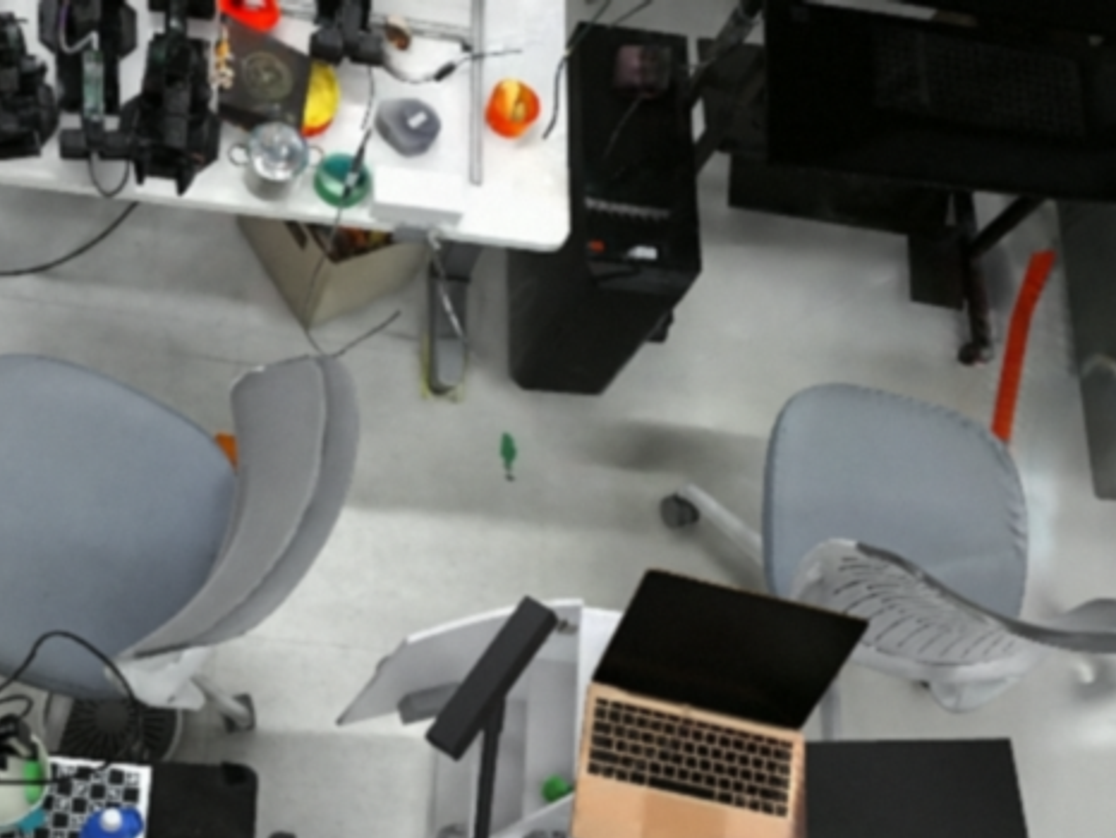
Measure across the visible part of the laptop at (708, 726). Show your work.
Actual size: about 30.6 cm
Endpoints: (586, 697), (804, 749)
Apparent size = sqrt((804 - 586)^2 + (749 - 697)^2) = 224 px
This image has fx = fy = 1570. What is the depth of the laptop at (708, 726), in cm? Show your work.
Depth = focal length * actual size / apparent size = 1570 * 30.6 / 224 = 214.5 cm
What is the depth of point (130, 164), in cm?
241.0
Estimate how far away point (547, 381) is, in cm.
309.1
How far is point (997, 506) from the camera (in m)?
2.74
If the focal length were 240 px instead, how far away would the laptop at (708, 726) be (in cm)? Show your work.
Depth = focal length * actual size / apparent size = 240 * 30.6 / 224 = 32.8 cm
